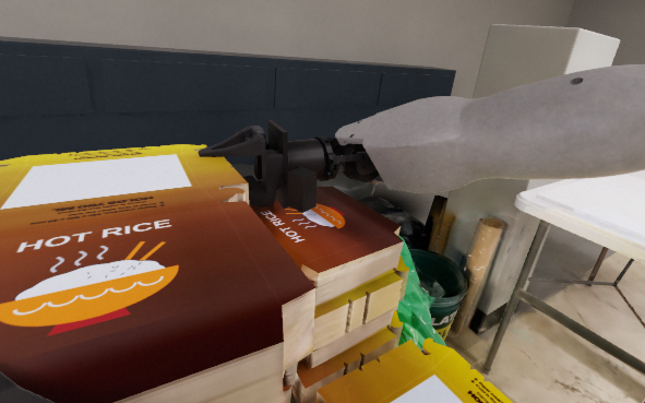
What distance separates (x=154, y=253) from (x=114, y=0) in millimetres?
2141

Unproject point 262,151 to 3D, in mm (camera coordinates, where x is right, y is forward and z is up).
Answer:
(-71, 420, 60)

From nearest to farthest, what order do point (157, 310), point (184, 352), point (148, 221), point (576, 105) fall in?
1. point (184, 352)
2. point (157, 310)
3. point (148, 221)
4. point (576, 105)

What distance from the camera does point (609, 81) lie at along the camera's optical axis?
0.996ft

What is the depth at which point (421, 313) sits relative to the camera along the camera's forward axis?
1.096 metres

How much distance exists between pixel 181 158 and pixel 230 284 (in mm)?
262

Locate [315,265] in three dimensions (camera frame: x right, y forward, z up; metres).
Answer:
(-0.007, 0.376, -0.067)

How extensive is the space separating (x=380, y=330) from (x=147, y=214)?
334mm

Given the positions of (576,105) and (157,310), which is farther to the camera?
(576,105)

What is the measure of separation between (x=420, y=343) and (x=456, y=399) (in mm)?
629

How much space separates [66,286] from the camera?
18.8 centimetres

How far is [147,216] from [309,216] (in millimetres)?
237

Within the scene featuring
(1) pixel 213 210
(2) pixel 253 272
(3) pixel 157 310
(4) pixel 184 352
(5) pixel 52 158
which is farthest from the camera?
(5) pixel 52 158

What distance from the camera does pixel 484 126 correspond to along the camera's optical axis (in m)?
0.366

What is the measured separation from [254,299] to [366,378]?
280mm

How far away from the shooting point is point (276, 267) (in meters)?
0.210

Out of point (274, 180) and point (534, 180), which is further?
point (534, 180)

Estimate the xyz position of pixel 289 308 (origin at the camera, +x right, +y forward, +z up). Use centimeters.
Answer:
(-1.7, 18.3, -5.4)

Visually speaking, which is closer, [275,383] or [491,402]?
[275,383]

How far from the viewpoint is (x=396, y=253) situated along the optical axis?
443mm

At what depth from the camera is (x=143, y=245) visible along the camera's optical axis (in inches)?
8.99

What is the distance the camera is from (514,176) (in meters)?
0.377

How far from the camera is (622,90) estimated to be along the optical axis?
295 millimetres
